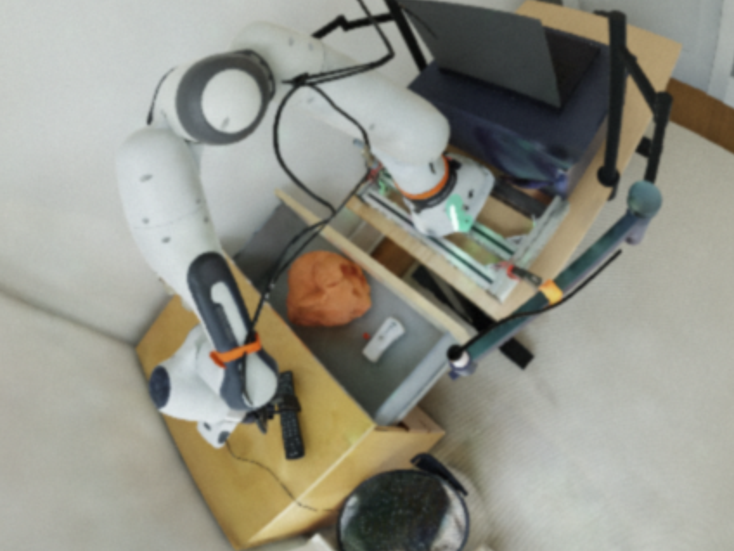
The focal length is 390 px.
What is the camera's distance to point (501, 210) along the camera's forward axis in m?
0.891

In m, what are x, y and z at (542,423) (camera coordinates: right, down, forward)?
(0.656, 0.545, 1.260)

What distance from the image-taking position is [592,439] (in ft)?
3.786

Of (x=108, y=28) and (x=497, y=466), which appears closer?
(x=108, y=28)

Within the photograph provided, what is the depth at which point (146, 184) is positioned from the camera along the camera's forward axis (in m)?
0.375

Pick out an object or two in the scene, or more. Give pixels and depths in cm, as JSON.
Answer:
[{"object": "black remote control", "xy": [289, 446], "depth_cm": 79.4}, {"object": "orange cloth", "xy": [336, 297], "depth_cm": 103.5}, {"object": "round black mesh container", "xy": [438, 492], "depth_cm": 95.4}]

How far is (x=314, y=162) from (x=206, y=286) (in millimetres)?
1045

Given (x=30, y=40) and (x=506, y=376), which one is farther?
(x=506, y=376)

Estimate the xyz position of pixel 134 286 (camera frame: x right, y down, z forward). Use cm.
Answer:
(-78.7, 4.7, 114.4)

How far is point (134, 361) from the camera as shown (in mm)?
1172

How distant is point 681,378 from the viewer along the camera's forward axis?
1.074 metres

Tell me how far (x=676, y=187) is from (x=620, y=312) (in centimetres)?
65.2

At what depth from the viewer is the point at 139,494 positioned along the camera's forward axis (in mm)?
689

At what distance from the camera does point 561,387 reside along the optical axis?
128.1cm

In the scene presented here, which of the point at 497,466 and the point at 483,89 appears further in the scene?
the point at 497,466

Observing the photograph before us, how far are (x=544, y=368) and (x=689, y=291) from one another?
688 mm

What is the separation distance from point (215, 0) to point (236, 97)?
798 millimetres

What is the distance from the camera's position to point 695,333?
3.613 feet
